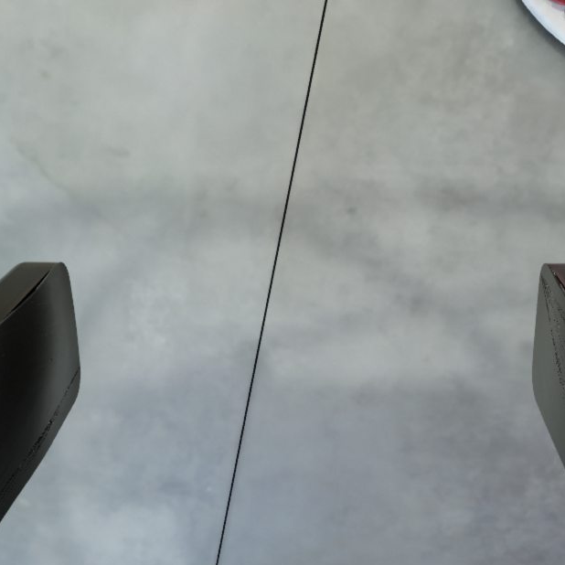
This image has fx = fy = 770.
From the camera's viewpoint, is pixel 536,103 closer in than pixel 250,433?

yes

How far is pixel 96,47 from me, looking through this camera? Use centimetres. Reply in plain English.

It's 19.3 cm away.

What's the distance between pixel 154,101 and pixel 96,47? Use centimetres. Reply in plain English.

Best guess: 1.9 cm.

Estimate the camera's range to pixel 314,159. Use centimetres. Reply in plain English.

20.0 cm, roughly.

